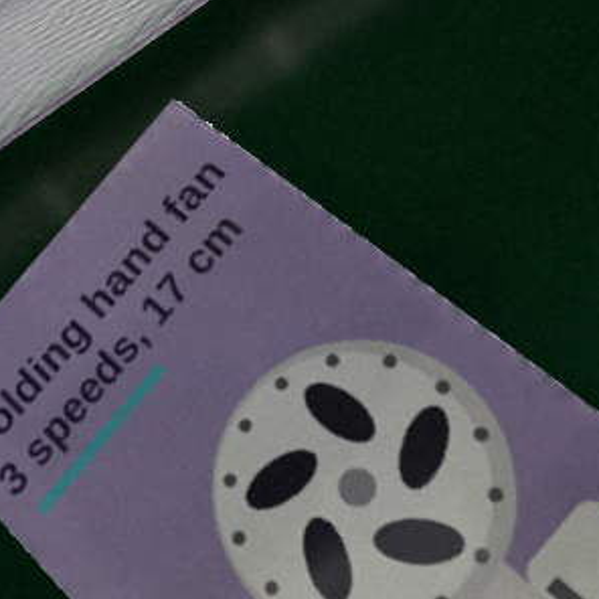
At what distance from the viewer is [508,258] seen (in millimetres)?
228

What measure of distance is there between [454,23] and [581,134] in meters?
0.04

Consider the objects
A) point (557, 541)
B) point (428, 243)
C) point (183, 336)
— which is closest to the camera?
point (557, 541)

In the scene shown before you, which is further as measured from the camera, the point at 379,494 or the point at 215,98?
the point at 215,98

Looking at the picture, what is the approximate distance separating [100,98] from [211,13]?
3.9 centimetres

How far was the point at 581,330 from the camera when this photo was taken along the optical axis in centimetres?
21.9

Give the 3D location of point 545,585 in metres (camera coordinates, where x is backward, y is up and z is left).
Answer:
(-0.143, -0.042, -0.036)

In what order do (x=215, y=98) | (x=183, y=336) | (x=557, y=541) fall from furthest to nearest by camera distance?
(x=215, y=98), (x=183, y=336), (x=557, y=541)

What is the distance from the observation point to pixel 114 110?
269mm

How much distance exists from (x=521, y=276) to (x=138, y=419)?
0.10m

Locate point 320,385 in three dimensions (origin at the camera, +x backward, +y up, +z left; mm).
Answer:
(-160, -14, -3)

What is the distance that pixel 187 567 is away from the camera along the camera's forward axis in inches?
6.18

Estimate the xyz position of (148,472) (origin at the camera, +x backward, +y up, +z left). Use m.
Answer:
(-0.163, -0.029, 0.026)

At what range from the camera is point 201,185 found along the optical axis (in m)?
0.18

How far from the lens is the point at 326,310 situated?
0.16 meters

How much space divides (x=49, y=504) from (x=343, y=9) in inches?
6.14

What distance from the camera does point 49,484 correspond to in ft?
0.55

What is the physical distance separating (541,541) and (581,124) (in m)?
0.12

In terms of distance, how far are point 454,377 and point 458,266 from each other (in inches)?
3.11

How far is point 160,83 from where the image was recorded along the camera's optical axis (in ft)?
0.88

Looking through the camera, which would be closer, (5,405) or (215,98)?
(5,405)

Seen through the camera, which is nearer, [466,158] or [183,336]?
[183,336]

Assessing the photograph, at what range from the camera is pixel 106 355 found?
172mm
